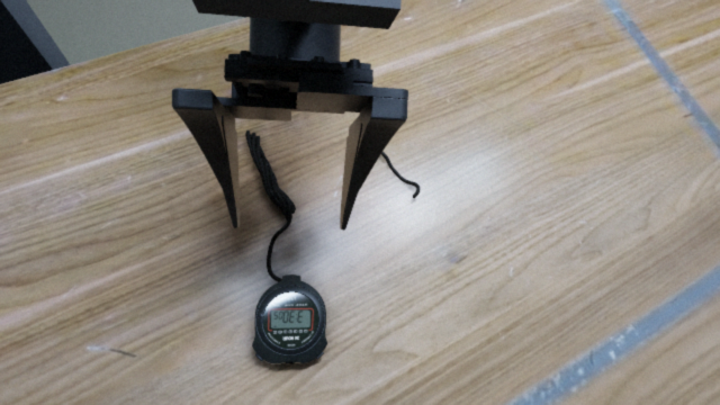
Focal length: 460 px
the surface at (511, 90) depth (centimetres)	51.1
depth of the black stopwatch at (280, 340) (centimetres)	36.1
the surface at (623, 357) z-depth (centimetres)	41.9
